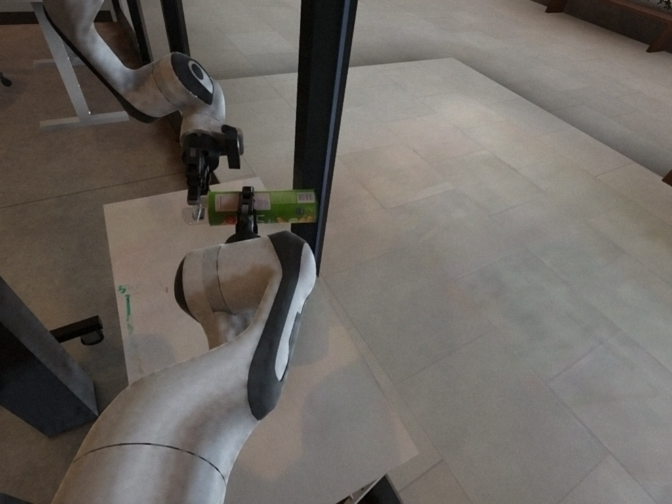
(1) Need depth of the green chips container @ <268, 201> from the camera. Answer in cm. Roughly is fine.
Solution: 70
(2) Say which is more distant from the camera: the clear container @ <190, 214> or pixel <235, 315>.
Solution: clear container @ <190, 214>
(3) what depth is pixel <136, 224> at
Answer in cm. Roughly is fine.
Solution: 87
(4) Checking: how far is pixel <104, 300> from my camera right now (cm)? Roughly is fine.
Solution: 154
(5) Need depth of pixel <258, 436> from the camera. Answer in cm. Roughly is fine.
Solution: 59
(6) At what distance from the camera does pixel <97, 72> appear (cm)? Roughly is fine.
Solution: 68
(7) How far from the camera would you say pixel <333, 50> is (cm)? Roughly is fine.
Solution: 65
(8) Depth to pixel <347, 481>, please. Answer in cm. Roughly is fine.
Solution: 56
